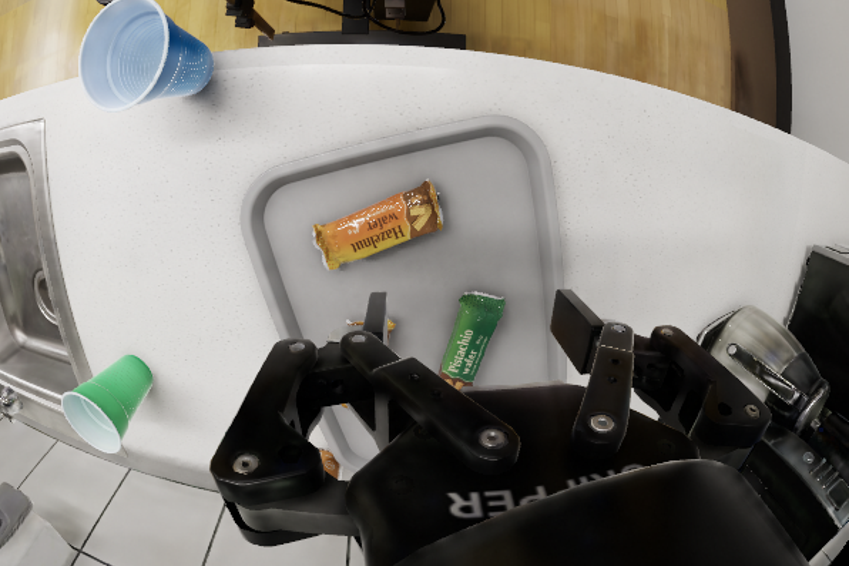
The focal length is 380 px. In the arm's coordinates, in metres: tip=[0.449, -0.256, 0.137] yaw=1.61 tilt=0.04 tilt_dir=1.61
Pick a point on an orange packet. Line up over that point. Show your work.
Orange packet: pixel (336, 247)
Going straight down, the gripper lands at: (428, 218)
Offset right in the picture ≈ -0.083 m
Offset up in the picture ≈ -0.025 m
Picture right, in the arm's axes = (cos(yaw), sin(yaw)) = (cos(1.61), sin(1.61)) = (-0.039, 0.999)
Picture up, in the arm's axes = (-sin(yaw), cos(yaw)) = (-0.999, -0.039)
Move = offset right × picture right + offset up × picture up = -0.083 × (-0.039, 0.999) + (-0.025) × (-0.999, -0.039) = (0.028, -0.082) m
New position = tip + move = (0.449, -0.256) + (0.028, -0.082) = (0.477, -0.338) m
Length of the move = √(0.028² + (-0.082)²) = 0.087 m
Lined up to begin with (within 0.02 m)? 0.087 ≥ 0.02, so no
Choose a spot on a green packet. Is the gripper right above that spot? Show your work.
Green packet: pixel (472, 317)
Going straight down, the gripper lands at: (428, 218)
Offset right in the picture ≈ 0.046 m
Offset up in the picture ≈ -0.100 m
Picture right, in the arm's axes = (cos(yaw), sin(yaw)) = (cos(1.61), sin(1.61)) = (-0.039, 0.999)
Picture up, in the arm's axes = (-sin(yaw), cos(yaw)) = (-0.999, -0.039)
Move = offset right × picture right + offset up × picture up = 0.046 × (-0.039, 0.999) + (-0.100) × (-0.999, -0.039) = (0.098, 0.050) m
New position = tip + move = (0.449, -0.256) + (0.098, 0.050) = (0.547, -0.206) m
Length of the move = √(0.098² + 0.050²) = 0.110 m
Lined up (within 0.02 m)? 0.110 ≥ 0.02, so no
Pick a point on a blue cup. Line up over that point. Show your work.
Blue cup: pixel (136, 43)
Going straight down, the gripper lands at: (428, 218)
Offset right in the picture ≈ -0.263 m
Offset up in the picture ≈ 0.174 m
Picture right, in the arm's axes = (cos(yaw), sin(yaw)) = (cos(1.61), sin(1.61)) = (-0.039, 0.999)
Picture up, in the arm's axes = (-sin(yaw), cos(yaw)) = (-0.999, -0.039)
Move = offset right × picture right + offset up × picture up = -0.263 × (-0.039, 0.999) + 0.174 × (-0.999, -0.039) = (-0.164, -0.270) m
New position = tip + move = (0.449, -0.256) + (-0.164, -0.270) = (0.285, -0.526) m
Length of the move = √((-0.164)² + (-0.270)²) = 0.316 m
Lined up to begin with (within 0.02 m)? 0.316 ≥ 0.02, so no
